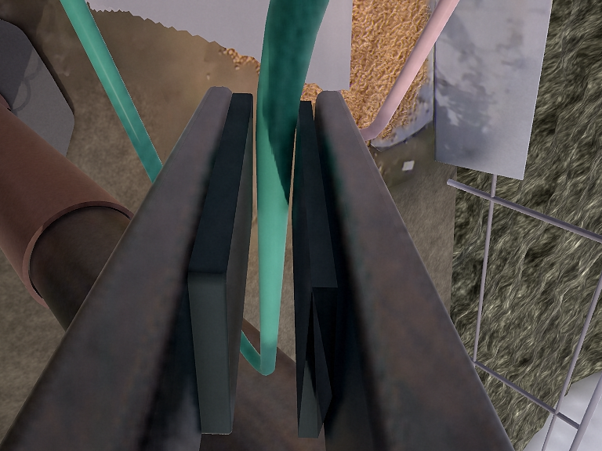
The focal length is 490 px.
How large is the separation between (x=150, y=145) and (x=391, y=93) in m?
0.093

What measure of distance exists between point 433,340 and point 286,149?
0.135 ft

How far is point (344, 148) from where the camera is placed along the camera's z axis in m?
0.056

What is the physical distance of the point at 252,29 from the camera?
222 millimetres

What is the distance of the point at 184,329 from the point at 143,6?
0.967ft

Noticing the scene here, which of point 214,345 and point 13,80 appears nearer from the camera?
point 214,345

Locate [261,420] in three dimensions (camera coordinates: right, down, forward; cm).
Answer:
(-3.0, 14.9, 37.3)

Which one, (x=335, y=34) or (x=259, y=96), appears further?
(x=335, y=34)

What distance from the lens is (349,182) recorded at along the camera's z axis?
0.049 m

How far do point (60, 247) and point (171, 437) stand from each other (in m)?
0.627

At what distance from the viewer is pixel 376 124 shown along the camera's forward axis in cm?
19.8

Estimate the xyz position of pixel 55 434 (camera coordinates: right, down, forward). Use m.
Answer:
(-0.013, 0.011, 0.025)

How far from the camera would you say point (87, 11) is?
4.66 inches

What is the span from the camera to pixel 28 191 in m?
0.679

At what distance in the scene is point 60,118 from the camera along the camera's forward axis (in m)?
1.330

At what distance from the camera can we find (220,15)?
235 mm

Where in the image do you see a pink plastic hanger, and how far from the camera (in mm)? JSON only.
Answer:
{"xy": [422, 51], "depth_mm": 168}
